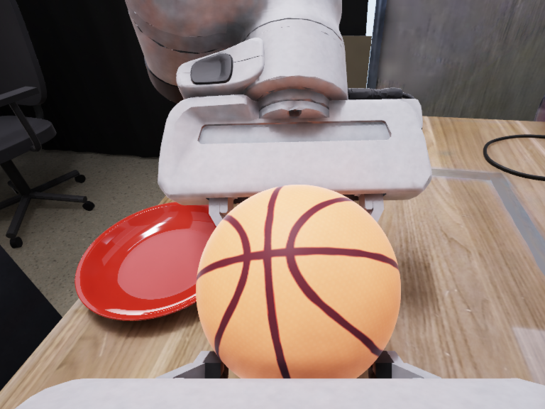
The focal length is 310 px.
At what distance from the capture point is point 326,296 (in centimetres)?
12.9

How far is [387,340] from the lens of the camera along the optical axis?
15.2 centimetres

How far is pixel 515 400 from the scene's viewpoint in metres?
0.104

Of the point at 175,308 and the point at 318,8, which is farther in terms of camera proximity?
the point at 175,308

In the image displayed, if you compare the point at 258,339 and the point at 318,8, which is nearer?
the point at 258,339

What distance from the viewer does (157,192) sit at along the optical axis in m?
2.024

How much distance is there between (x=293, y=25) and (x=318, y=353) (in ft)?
0.689

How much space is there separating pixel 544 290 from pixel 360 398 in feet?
0.943

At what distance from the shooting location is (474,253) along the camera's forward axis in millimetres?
324

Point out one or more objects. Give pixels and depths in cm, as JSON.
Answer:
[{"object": "orange ball", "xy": [313, 253], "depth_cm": 13.4}]

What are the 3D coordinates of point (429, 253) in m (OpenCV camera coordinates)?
(0.172, 0.053, 0.329)

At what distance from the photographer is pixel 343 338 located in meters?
0.131

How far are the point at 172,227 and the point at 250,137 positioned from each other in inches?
7.89

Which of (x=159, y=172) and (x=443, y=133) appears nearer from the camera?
(x=159, y=172)

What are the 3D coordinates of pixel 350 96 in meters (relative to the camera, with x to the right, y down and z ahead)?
(0.064, -0.088, 0.249)

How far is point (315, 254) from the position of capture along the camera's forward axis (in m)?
0.134

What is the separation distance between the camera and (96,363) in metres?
0.269

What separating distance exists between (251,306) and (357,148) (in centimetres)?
14.4
